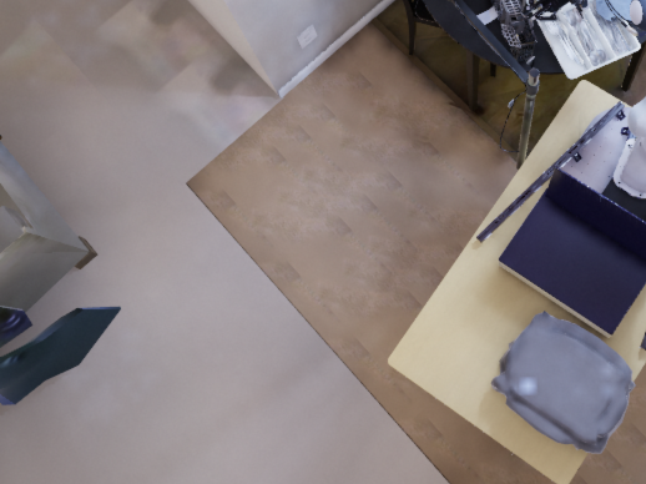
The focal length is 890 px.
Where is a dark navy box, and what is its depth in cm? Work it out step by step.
Location: (607, 248)
Edge pixels: (528, 213), (642, 288)
Apparent size = sqrt((642 - 528)^2 + (288 - 213)^2) = 136 px
Physical size: about 42.0 cm
Depth = focal length * physical size / apparent size = 890 * 42.0 / 136 = 274.9 cm
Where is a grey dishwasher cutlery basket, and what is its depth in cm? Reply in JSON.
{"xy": [509, 33], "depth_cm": 321.3}
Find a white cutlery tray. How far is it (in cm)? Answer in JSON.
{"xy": [602, 43], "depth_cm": 324.7}
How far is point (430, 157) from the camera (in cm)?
396.8
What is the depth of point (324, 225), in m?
3.930
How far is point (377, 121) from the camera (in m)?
4.034
